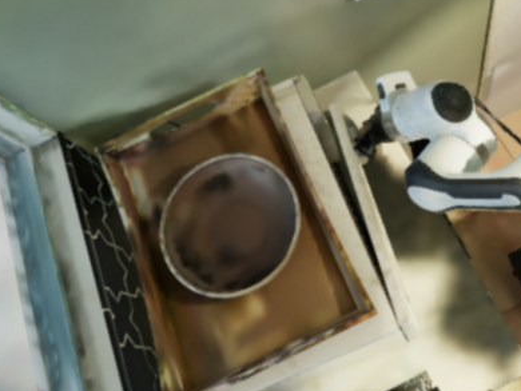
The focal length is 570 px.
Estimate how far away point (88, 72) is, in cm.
107.2
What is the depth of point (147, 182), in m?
1.105
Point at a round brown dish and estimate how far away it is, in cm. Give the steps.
Pixel: (221, 214)
Opposite edges: (230, 153), (230, 297)
Apparent span = 297 - 153 = 144 px
Physical span ~ 25.1 cm
Depth = focal length * physical span / apparent span = 570 * 25.1 / 144 = 99.4 cm
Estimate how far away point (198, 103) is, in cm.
109.1
